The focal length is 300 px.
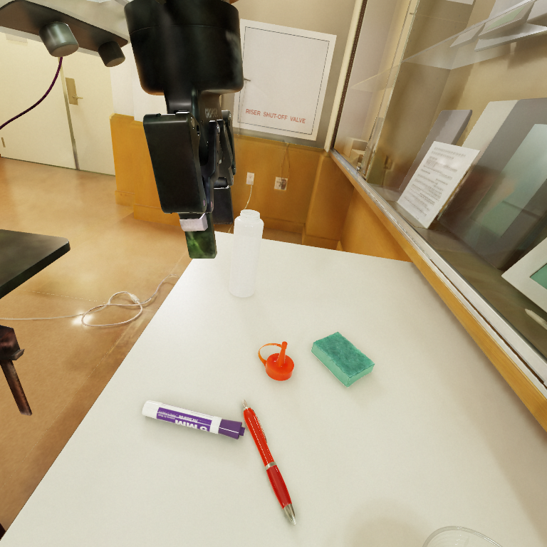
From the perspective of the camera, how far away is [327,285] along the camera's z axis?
27.00 inches

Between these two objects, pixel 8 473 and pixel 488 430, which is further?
pixel 8 473

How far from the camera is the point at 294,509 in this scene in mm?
292

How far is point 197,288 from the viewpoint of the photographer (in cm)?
59.7

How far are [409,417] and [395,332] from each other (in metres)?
0.188

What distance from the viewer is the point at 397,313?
627 millimetres

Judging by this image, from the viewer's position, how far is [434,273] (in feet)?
1.943

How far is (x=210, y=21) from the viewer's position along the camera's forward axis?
181 mm

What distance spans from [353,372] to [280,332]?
14.0cm

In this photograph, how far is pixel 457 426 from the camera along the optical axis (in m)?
0.404

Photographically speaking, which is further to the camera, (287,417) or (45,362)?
(45,362)

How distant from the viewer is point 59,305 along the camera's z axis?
1625 mm

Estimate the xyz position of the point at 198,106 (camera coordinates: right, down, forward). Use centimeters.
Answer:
(-5.0, -11.1, 19.8)

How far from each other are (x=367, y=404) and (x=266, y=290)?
0.296 m

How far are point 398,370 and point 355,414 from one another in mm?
129

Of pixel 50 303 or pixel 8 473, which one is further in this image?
pixel 50 303

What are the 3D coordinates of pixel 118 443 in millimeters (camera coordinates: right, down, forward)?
(-167, 183, 322)

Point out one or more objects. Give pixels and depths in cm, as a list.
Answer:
- green sponge [335, 355]: 46.0 cm
- white bottle [247, 236]: 52.4 cm
- orange bottle cap [278, 367]: 42.9 cm
- red pen [258, 440]: 33.5 cm
